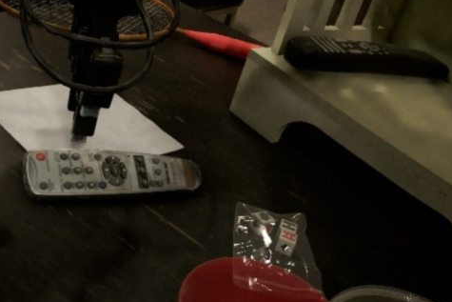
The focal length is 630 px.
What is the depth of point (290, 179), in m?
0.69
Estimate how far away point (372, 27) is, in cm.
85.5
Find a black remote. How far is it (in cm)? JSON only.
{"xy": [313, 59], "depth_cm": 72.7}
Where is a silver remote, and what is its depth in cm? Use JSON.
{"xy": [53, 173], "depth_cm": 55.1}
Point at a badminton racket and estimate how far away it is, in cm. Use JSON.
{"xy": [213, 42], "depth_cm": 95.6}
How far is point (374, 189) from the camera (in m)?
0.72
